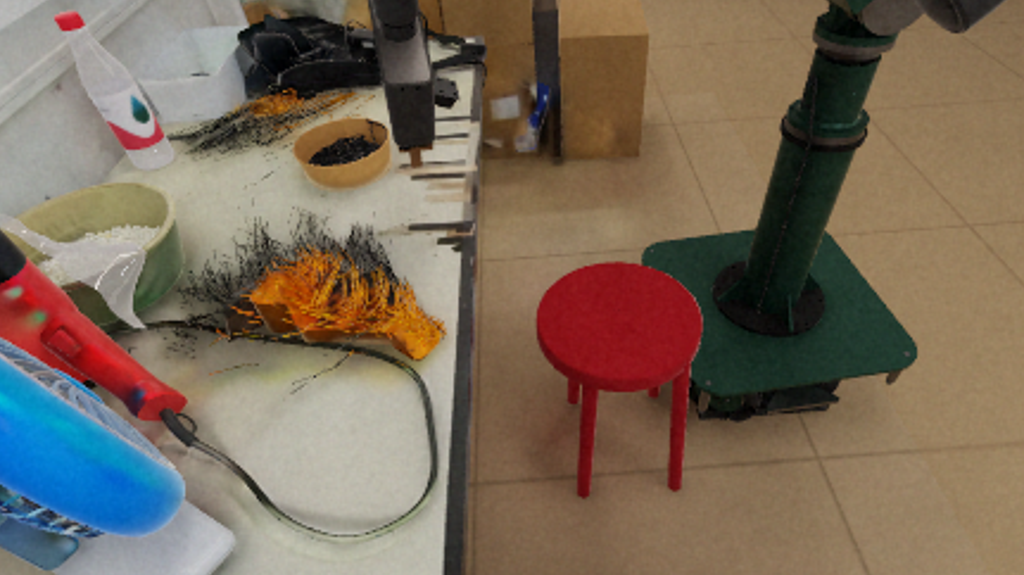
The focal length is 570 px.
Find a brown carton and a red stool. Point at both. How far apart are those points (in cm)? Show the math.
Brown carton: at (604, 51), depth ≈ 196.9 cm
Red stool: at (614, 321), depth ≈ 106.0 cm
Offset across the image ≈ 94.5 cm
Depth offset = 196.9 - 106.0 = 90.9 cm
Distance = sqrt(offset across the image^2 + depth offset^2) = sqrt(94.5^2 + 90.9^2) = 131.1 cm
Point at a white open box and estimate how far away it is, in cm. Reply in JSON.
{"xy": [181, 60], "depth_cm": 110.7}
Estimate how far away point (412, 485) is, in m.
0.52
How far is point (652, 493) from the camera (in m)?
1.30
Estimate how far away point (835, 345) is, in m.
1.24
